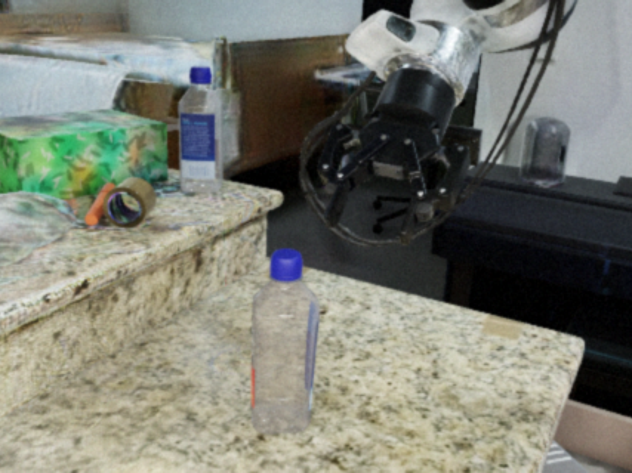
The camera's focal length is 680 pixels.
how far away is the empty water bottle at pixel column 283, row 309 from the transparent cover at pixel column 545, row 138
Use cm. Reply in plain English. Answer: Around 136.1 cm.
How far is point column 58, row 297 away from point column 76, row 204? Use cm. Reply in plain English. Answer: That's roughly 28.2 cm.
Range to the transparent cover at pixel column 545, row 138? Use cm. Reply in plain English. Answer: Estimated at 178.3 cm.
